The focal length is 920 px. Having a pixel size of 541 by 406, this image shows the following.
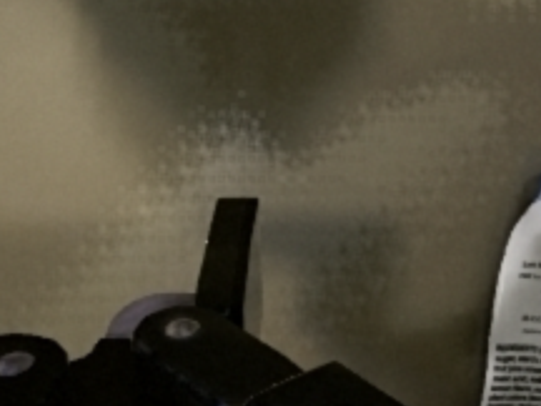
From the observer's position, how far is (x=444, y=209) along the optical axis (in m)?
0.233

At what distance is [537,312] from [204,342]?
0.148m

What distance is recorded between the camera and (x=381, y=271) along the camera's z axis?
24.0 cm

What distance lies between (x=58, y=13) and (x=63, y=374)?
0.130m

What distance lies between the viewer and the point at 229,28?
219 millimetres

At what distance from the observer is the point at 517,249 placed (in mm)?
231

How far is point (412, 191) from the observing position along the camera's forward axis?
0.232 metres

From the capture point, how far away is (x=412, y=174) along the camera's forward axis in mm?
230

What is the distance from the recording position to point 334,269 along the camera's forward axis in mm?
240

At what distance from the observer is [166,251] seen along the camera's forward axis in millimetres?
240

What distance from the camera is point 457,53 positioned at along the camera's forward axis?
8.62 inches

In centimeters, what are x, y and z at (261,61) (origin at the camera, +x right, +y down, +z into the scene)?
(-0.2, -3.4, 22.2)

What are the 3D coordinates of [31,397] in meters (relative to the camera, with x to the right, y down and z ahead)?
(-0.025, 0.021, 0.104)

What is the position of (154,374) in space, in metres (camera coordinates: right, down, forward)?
(-0.013, 0.019, 0.108)
